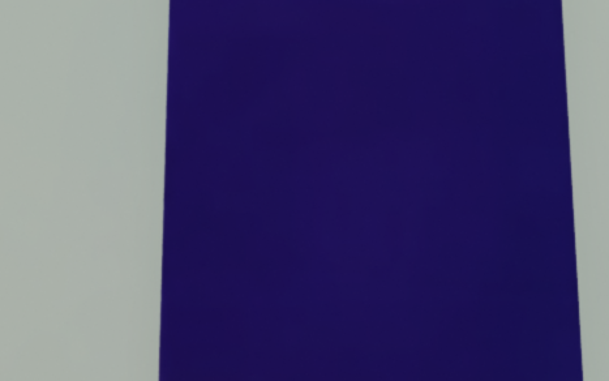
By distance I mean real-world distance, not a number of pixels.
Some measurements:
**how far away is pixel column 291, row 338 from pixel column 223, row 103**
3.6 cm

**Pixel column 447, row 71 from pixel column 570, row 202, distance?**
2.6 cm

**Let me know the depth of pixel column 253, row 31.**
11.4 cm

**Quick check: how far is pixel column 253, row 31 from pixel column 192, row 90?**
1.3 cm

